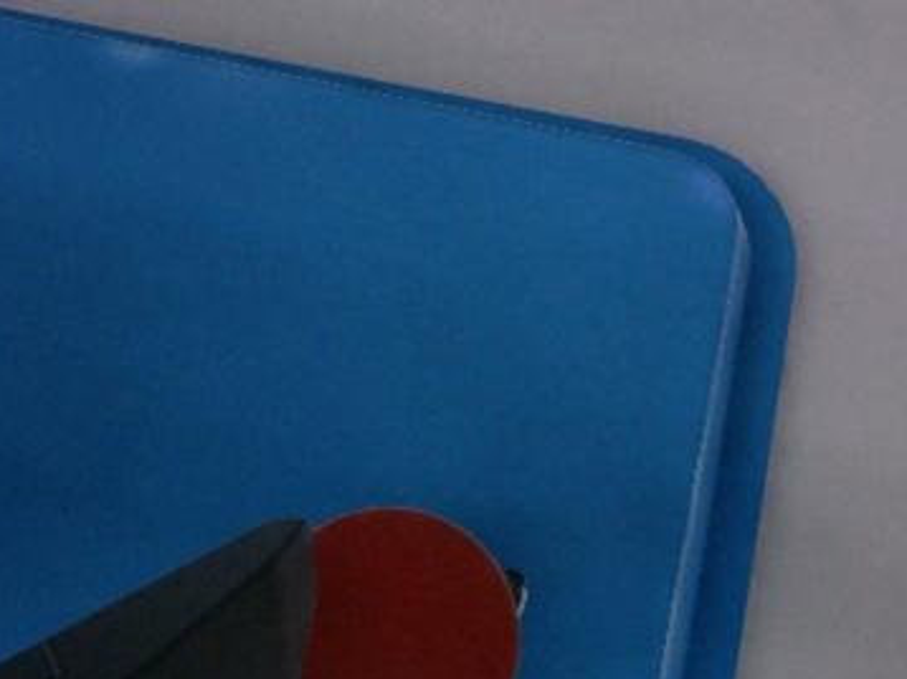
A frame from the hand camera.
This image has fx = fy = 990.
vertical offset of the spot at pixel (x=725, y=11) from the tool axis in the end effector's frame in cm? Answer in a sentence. In the eye-in-hand camera, the up/down gap between the gripper's aim and the spot at pixel (x=725, y=11) is 6.3 cm up.
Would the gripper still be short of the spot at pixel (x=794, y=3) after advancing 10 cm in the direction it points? yes
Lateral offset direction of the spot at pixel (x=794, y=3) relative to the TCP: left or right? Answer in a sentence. Relative to my fingers, the spot at pixel (x=794, y=3) is on my right.
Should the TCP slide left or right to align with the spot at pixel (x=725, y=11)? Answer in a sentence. Relative to the gripper, the spot at pixel (x=725, y=11) is on the right.
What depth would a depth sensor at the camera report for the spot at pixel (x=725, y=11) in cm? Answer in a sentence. The distance between the lens and the spot at pixel (x=725, y=11) is 30.3 cm.
